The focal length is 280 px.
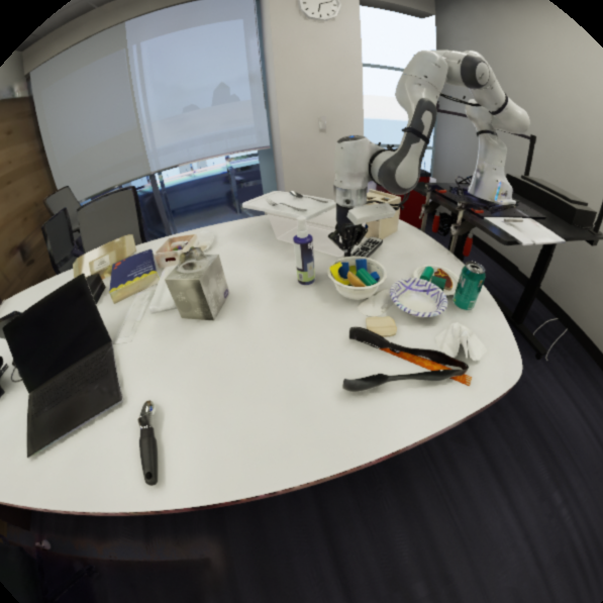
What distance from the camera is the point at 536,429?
96.5 centimetres

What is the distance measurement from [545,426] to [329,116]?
8.396ft

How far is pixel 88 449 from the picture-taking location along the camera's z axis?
0.407 m

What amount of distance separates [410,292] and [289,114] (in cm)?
184.0

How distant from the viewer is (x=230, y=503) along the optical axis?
0.358m

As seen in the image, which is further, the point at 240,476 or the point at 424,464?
the point at 424,464

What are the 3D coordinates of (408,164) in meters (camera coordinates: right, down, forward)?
(0.237, -0.314, 0.544)

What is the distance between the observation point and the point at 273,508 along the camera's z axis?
90.1 centimetres

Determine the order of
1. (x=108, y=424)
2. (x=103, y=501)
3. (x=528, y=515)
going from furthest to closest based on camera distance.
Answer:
(x=528, y=515)
(x=108, y=424)
(x=103, y=501)

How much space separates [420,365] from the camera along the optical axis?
1.727ft

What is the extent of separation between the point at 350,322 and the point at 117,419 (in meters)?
0.581

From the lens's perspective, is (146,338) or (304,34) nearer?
(146,338)

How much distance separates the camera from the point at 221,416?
476mm

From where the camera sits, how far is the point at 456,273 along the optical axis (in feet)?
2.557

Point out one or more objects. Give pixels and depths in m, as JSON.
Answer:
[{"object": "white crumpled tissue", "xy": [453, 335], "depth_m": 0.576}, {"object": "black laptop", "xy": [66, 362], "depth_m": 0.574}, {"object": "grey tissue box", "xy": [206, 290], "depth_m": 0.644}]

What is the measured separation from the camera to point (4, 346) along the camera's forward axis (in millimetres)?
697

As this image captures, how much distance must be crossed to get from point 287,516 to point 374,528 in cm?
35.3

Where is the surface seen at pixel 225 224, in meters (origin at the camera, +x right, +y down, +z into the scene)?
(-0.343, -0.351, 1.200)
